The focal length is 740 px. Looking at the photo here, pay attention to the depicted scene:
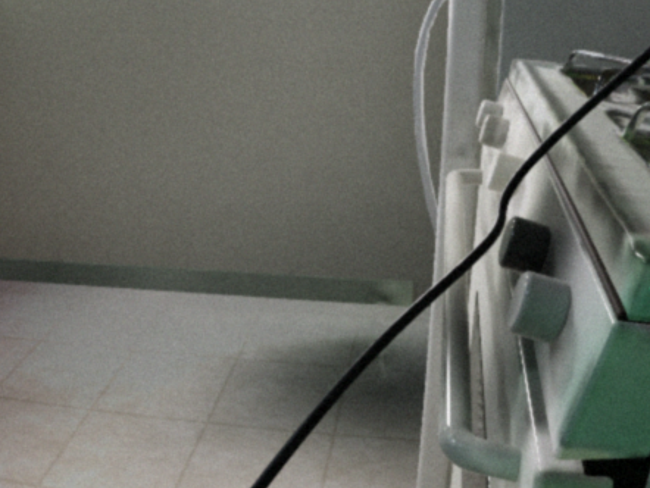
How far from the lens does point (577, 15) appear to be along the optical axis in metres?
1.015

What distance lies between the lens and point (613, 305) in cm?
33.5

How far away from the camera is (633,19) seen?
100.0cm

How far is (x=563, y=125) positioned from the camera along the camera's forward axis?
263 millimetres

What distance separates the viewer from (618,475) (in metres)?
0.354

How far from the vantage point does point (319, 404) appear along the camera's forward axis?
211mm
